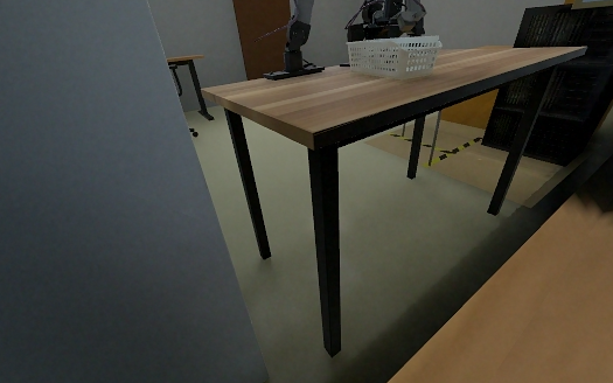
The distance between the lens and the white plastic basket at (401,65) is 563 mm.
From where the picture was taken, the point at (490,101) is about 2048 mm away.
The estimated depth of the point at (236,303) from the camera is 525 mm.
